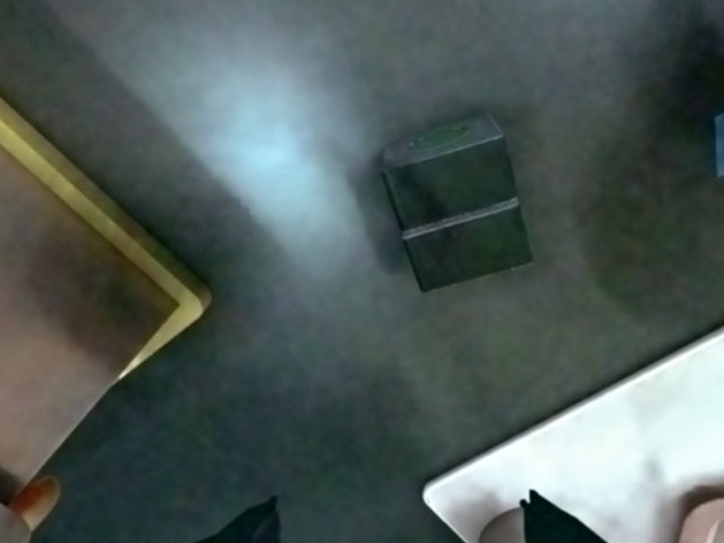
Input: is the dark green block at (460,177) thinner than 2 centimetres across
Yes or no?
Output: No
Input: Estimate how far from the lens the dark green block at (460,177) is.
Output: The camera is 13.9 centimetres from the dark green block at (460,177).
